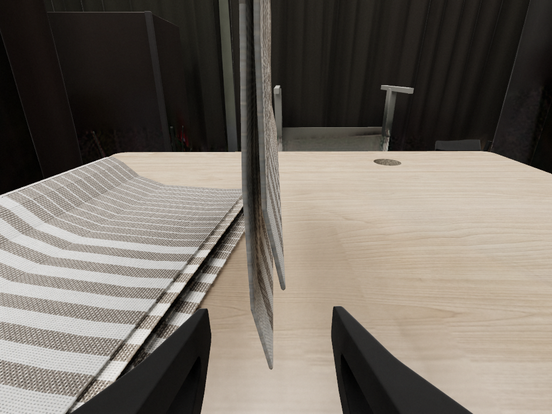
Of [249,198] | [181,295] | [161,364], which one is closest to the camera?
[161,364]

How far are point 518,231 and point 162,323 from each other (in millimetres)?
358

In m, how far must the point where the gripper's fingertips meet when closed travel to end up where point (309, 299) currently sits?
0.127

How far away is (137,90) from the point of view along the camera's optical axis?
5.194 feet

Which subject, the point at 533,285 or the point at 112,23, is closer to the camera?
the point at 533,285

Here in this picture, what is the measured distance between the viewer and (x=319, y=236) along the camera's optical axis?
12.33 inches

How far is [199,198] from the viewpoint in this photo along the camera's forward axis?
1.226 feet

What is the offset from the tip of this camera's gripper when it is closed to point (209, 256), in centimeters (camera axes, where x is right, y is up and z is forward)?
(-5.7, -0.4, 16.3)

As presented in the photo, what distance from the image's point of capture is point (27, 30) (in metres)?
1.253

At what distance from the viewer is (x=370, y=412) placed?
0.084 metres

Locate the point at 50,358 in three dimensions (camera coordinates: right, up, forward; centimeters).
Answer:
(-12.3, -8.2, 16.5)

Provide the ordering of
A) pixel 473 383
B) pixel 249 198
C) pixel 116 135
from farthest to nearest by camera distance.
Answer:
pixel 116 135 > pixel 473 383 > pixel 249 198

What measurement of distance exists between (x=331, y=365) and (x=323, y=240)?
144mm

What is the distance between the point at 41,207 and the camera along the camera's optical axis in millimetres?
297

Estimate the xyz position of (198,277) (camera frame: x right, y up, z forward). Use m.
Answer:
(-0.063, -0.057, 0.245)

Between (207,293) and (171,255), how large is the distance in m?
0.049

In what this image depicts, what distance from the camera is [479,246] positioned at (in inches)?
11.62

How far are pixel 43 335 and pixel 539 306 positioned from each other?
0.330m

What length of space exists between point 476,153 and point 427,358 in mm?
591

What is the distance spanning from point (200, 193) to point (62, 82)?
146.6 centimetres

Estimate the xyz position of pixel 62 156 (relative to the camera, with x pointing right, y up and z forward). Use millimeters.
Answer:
(-1036, 245, 1473)

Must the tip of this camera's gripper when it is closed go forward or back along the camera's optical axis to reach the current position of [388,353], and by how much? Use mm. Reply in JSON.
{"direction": "back", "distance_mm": 34}

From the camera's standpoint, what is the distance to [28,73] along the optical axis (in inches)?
51.83

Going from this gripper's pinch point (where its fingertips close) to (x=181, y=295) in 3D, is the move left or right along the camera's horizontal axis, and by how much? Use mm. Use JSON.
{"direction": "left", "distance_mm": 67}

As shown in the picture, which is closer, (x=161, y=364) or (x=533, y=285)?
(x=161, y=364)

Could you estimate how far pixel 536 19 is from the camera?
1.292m

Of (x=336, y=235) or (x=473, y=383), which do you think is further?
(x=336, y=235)
